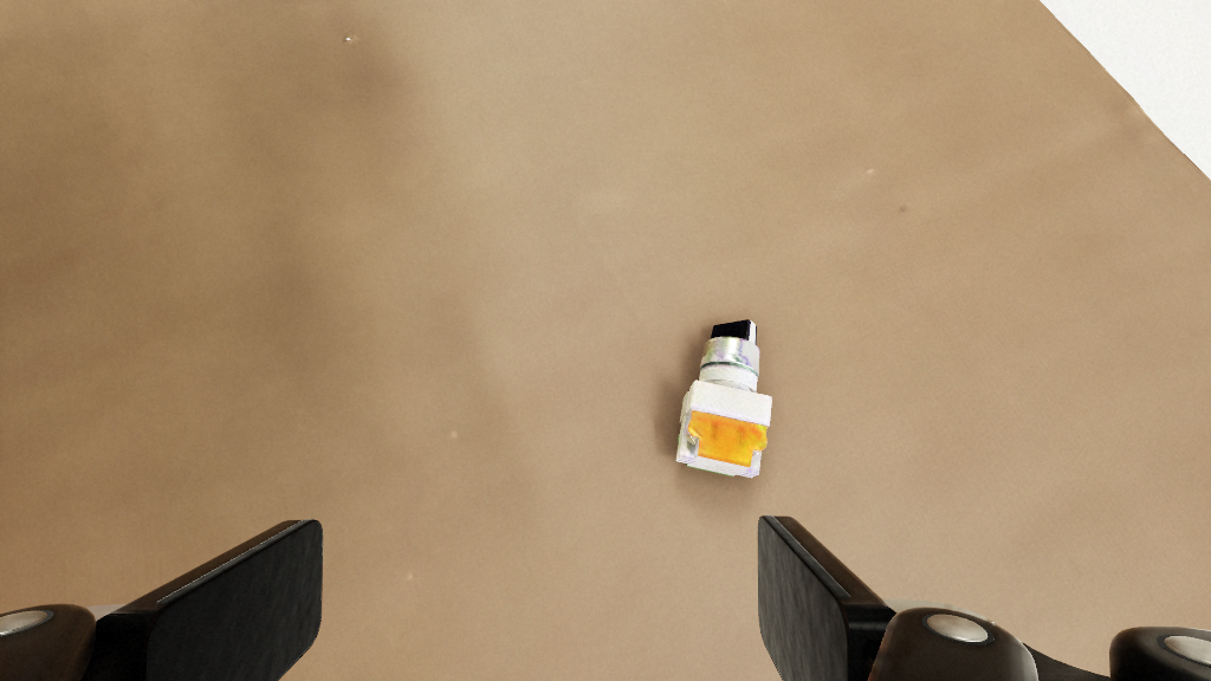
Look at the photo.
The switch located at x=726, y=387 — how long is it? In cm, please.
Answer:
About 7.6 cm.
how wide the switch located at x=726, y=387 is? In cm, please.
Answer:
About 3.8 cm.
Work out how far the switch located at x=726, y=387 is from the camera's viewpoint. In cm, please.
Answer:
About 24.4 cm.
